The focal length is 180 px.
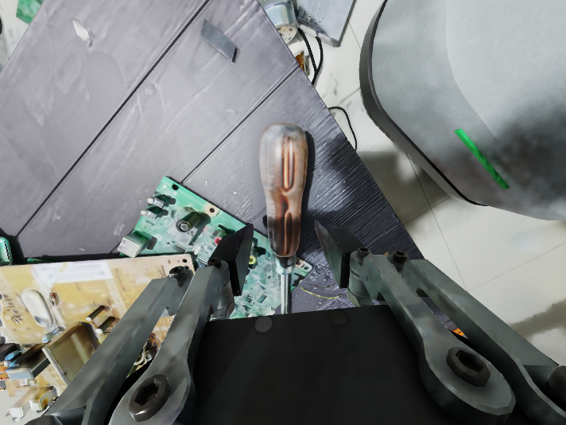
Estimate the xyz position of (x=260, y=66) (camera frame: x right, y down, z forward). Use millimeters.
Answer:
(-15, -98, 120)

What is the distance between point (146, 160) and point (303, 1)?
0.480m

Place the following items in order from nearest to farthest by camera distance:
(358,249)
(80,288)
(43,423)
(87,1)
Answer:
(43,423) → (358,249) → (87,1) → (80,288)

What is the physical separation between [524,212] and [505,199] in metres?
0.043

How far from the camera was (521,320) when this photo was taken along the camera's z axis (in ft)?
2.453

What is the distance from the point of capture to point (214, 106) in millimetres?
127

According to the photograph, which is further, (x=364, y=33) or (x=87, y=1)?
(x=364, y=33)

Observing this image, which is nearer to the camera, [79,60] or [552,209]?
[79,60]

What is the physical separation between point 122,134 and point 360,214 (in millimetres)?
197

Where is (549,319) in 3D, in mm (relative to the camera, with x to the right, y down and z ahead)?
(1168, 468, 752)

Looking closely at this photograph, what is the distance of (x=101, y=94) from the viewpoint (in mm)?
123

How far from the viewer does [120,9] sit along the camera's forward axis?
0.109 metres

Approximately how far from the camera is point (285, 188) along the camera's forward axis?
4.49 inches

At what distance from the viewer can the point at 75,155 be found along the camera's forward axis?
13.5 centimetres

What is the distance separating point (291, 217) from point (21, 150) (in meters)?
0.204

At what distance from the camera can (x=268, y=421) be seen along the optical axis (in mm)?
29

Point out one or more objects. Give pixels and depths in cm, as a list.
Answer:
- long screwdriver (284,198): 11.8 cm
- flat strip (226,48): 11.4 cm

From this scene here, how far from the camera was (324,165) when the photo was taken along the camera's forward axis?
0.467 ft
